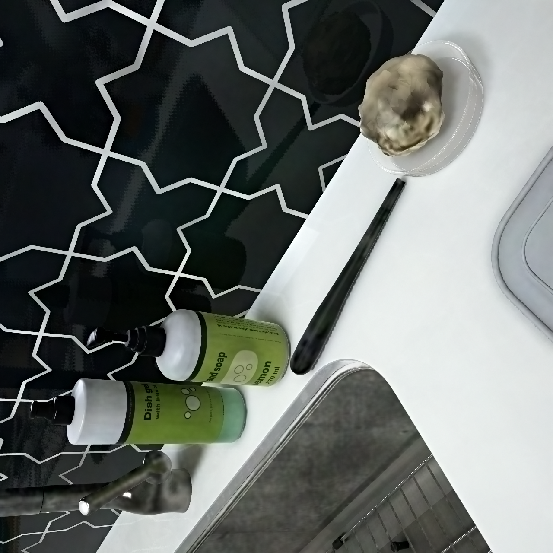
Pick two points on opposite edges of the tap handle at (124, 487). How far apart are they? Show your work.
Actual size: about 11.1 cm
Edge pixels: (85, 515), (169, 457)
Size in pixels = sqrt((169 - 85)^2 + (515 - 457)^2) = 102 px
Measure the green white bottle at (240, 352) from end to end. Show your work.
Actual size: about 12.6 cm
Edge pixels: (165, 342), (288, 359)
Size in pixels = sqrt((288 - 165)^2 + (359 - 342)^2) = 124 px
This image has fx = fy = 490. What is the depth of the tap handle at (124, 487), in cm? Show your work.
Distance from the camera = focal length * actual size / size in pixels = 490 * 11.1 / 102 = 53.3 cm
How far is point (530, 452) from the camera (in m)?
0.29
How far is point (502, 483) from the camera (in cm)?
29.8
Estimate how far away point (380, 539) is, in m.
0.67
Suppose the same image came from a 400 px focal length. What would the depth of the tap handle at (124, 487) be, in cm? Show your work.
Distance from the camera = focal length * actual size / size in pixels = 400 * 11.1 / 102 = 43.5 cm
